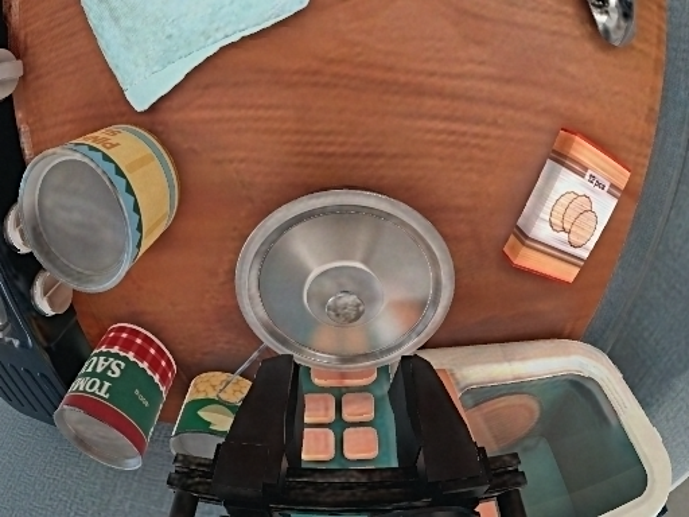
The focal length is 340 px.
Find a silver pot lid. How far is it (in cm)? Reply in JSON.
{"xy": [350, 286], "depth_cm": 15.0}
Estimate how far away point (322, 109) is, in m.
0.143
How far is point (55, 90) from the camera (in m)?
0.126
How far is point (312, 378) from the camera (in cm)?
19.0
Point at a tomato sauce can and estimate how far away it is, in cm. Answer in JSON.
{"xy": [139, 385], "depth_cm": 17.7}
